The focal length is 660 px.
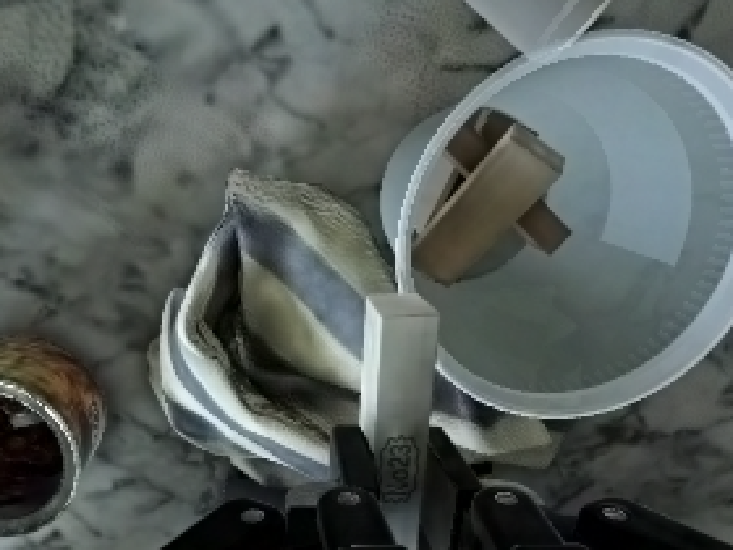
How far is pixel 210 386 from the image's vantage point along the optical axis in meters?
0.264

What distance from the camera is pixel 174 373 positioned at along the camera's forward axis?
0.938 feet

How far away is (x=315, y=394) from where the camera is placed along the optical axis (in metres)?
0.288

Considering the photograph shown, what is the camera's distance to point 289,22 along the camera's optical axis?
32.2 centimetres

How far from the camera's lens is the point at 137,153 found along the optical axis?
32.2 cm

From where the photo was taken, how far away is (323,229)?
27.2 centimetres

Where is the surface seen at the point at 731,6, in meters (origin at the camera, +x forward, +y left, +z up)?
(0.350, -0.160, 0.114)

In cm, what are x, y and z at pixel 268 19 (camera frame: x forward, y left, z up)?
(32.0, 4.8, 11.0)

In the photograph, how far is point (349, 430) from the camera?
15.7 cm

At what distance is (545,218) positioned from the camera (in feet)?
1.030

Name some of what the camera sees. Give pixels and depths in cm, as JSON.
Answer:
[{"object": "wooden block", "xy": [404, 320], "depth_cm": 14.1}]
